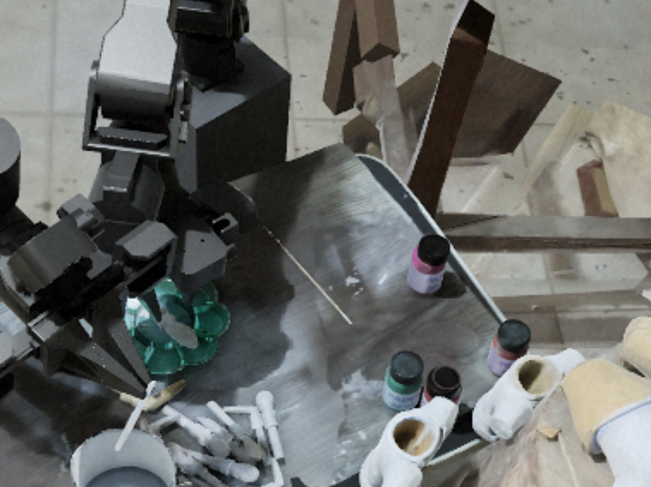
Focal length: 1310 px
1. Seen from the camera, which is farther off, the spot at (136, 208) or the spot at (583, 306)?
spot at (583, 306)
2. The white puppet torso at (404, 455) is how far from the camera, in m? A rough figure will do. Just the number.
1.1
3. From where the camera sits, does the spot at (146, 314) lie nearer than the spot at (535, 340)?
yes
4. Does the spot at (612, 143) lie farther from the camera than the spot at (164, 122)?
yes
